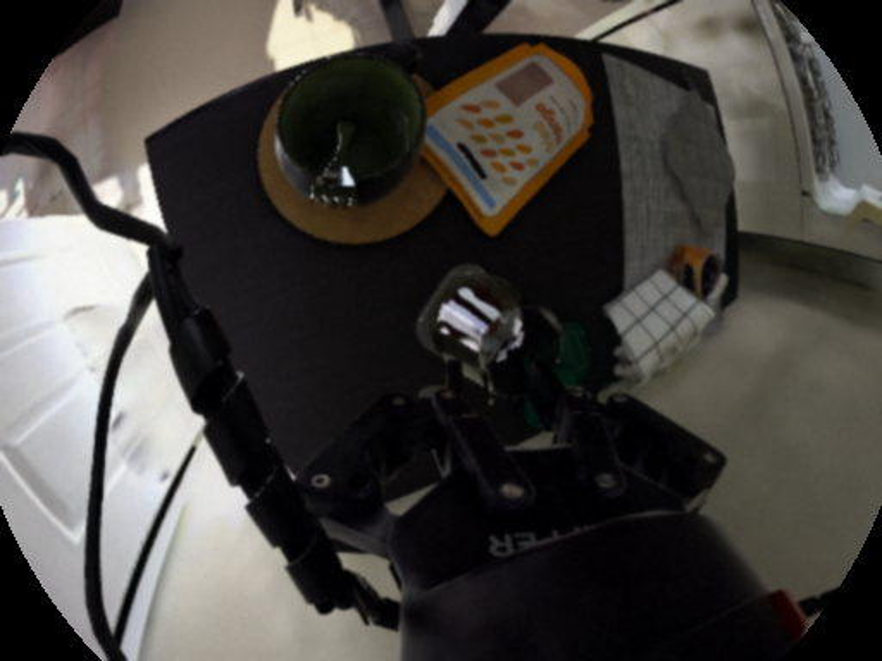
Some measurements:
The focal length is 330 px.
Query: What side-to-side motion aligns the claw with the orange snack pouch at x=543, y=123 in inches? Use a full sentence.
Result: Compared with the fingertips, the orange snack pouch sits off to the side by 2.8 inches to the right.
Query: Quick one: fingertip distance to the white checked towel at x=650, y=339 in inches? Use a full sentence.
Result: Distance from the claw tips to the white checked towel is estimated at 11.7 inches.
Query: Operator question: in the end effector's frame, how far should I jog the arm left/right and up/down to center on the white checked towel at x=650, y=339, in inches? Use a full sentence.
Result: In gripper coordinates, pointing the fingers straight at the white checked towel at x=650, y=339 calls for a shift of 9.3 inches to the right and 1.7 inches down.
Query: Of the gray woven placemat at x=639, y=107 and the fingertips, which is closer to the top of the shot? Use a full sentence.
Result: The gray woven placemat at x=639, y=107 is closer to the top edge than the fingertips.
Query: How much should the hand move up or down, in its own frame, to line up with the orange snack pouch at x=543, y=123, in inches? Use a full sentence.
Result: The TCP, moving up or down in the gripper's frame to center on the orange snack pouch at x=543, y=123, needs to go 7.4 inches up.
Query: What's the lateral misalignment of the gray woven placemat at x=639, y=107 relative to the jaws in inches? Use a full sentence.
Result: I need to move sideways to line up with the gray woven placemat, and the move is 9.9 inches to the right.
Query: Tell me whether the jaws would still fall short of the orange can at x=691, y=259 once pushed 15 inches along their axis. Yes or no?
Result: No.
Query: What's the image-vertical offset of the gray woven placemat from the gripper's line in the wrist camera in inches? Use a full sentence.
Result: On the wrist cam picture, the gray woven placemat is away from where the fingers aim, vertically, by 10.9 inches up.
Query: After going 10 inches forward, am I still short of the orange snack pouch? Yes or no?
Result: No.
